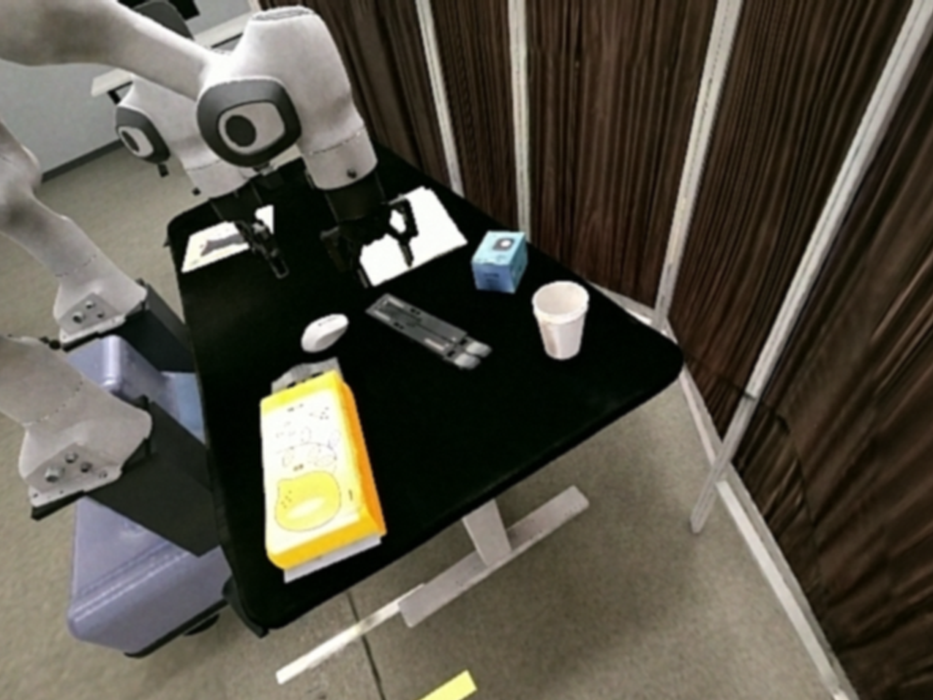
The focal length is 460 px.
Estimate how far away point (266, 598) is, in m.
0.581
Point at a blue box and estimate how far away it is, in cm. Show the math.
Position in the image: (494, 258)
Edges: (498, 232), (498, 290)
Size in pixels = 290 - 232 = 58 px
Actual size ~ 10.7 cm
Depth = focal length * actual size / size in pixels = 460 * 10.7 / 58 = 84.9 cm
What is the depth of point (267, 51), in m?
0.473
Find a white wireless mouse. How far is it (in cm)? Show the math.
Position in the image: (327, 334)
Edges: (303, 347), (345, 316)
Size in pixels = sqrt((345 - 303)**2 + (347 - 316)**2) = 52 px
Actual size ~ 10.2 cm
Depth = focal length * actual size / size in pixels = 460 * 10.2 / 52 = 90.2 cm
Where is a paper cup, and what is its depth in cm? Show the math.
Position in the image: (565, 305)
Edges: (533, 302), (587, 302)
Size in pixels = 587 - 533 = 54 px
Actual size ~ 7.5 cm
Depth = focal length * actual size / size in pixels = 460 * 7.5 / 54 = 63.9 cm
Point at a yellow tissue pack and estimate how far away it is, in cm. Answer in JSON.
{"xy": [318, 506], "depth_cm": 55.4}
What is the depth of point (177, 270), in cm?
122.8
